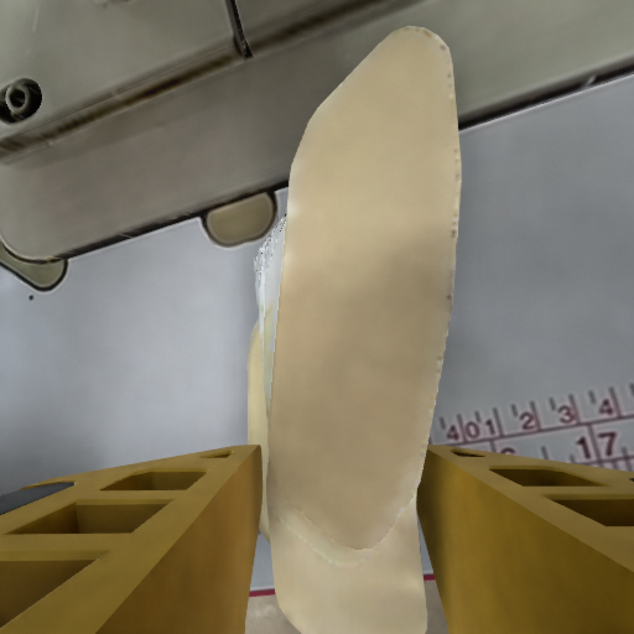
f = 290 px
Estimate the real-world distance between point x=321, y=327 and point x=69, y=27. Use a full sentence.
In the real scene, point x=321, y=327 and point x=69, y=27 are separated by 12.7cm, point to point.
How far back from the lens is point x=321, y=327? Use a full sentence.
Point x=321, y=327 has a depth from the camera of 5.7cm.
Along the viewing direction, how far away is point x=50, y=45? Use a full sentence.
The camera depth at point x=50, y=45 is 9.4cm.
Which has more distance from the camera: point x=212, y=84 or point x=48, y=512? Use a full sentence.
Looking at point x=48, y=512 and point x=212, y=84, the one further back is point x=212, y=84.
Checking: how far is point x=103, y=426 from my camera right now? Use a full sentence.
The distance between the camera and point x=103, y=426 comes out to 10.7cm.
